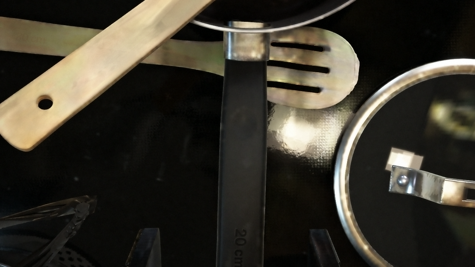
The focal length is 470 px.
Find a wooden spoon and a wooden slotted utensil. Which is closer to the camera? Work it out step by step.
Wooden spoon: at (58, 81), depth ≈ 22.8 cm
Wooden slotted utensil: at (342, 79), depth ≈ 34.0 cm
Compare the depths: 22.8 < 34.0
Answer: wooden spoon
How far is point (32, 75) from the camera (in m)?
0.367
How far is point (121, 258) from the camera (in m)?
0.376
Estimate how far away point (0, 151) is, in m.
0.375
